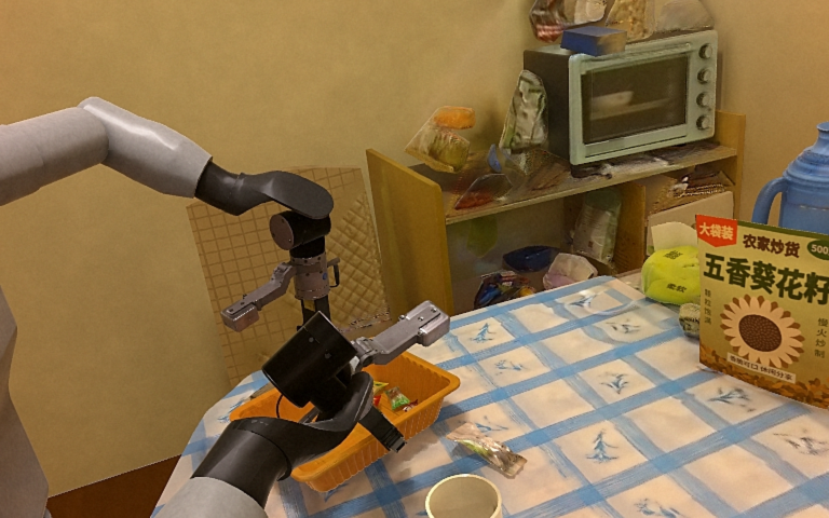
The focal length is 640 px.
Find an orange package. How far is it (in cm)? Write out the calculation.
Location: (458, 122)
Opposite edges: (431, 116), (476, 120)
Size in pixels = √((476 − 431)² + (120 − 116)²) = 45 px
True size ≈ 12.6 cm
Depth = focal length × true size / size in pixels = 640 × 12.6 / 45 = 179.2 cm
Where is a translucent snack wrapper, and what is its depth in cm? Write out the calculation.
Location: (507, 465)
Opposite edges: (456, 428), (521, 467)
Size in pixels = √((521 − 456)² + (467 − 428)²) = 76 px
True size ≈ 10.4 cm
Depth = focal length × true size / size in pixels = 640 × 10.4 / 76 = 87.6 cm
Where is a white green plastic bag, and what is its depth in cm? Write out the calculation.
Location: (522, 130)
Opposite edges: (515, 165), (540, 79)
Size in pixels = √((540 − 515)² + (165 − 79)²) = 90 px
True size ≈ 25.3 cm
Depth = focal length × true size / size in pixels = 640 × 25.3 / 90 = 179.9 cm
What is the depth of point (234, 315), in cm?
93.7
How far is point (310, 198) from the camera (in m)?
0.965
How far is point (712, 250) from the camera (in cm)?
90.2
